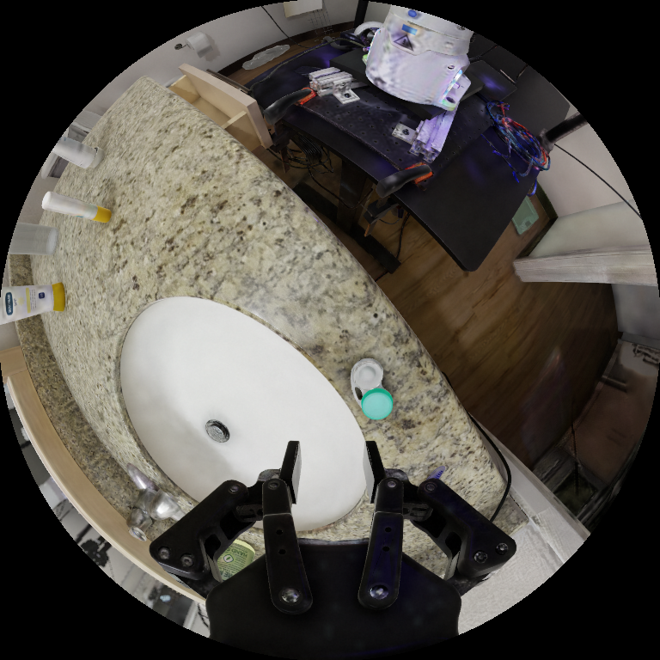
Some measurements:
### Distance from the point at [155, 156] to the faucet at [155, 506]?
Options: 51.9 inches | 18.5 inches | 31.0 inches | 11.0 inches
18.5 inches

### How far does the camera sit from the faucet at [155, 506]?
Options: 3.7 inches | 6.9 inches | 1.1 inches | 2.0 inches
6.9 inches

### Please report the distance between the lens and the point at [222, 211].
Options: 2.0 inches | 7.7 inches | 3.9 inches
7.7 inches

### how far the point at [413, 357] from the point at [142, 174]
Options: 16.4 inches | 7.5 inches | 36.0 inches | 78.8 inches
16.4 inches

